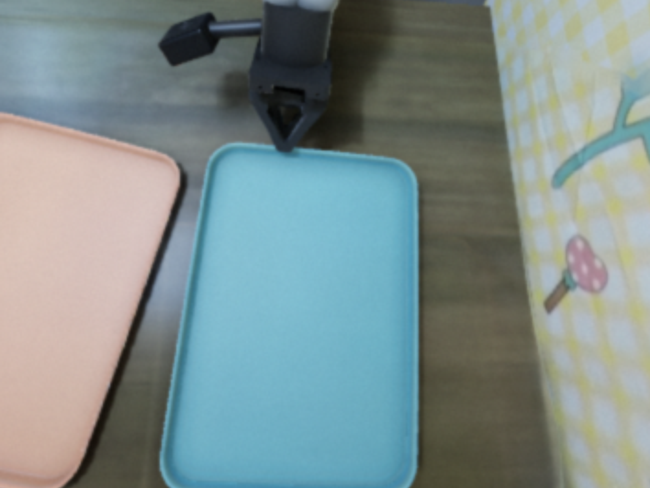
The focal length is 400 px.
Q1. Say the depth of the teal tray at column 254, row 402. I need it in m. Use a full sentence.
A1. In this image, the depth of the teal tray at column 254, row 402 is roughly 0.393 meters.

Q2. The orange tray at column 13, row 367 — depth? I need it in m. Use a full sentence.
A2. Seen from the camera, the orange tray at column 13, row 367 lies at a depth of 0.391 meters.

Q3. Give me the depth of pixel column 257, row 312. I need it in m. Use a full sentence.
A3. Pixel column 257, row 312 lies at roughly 0.400 meters from the camera.

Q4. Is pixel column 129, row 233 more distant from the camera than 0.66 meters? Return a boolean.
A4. false

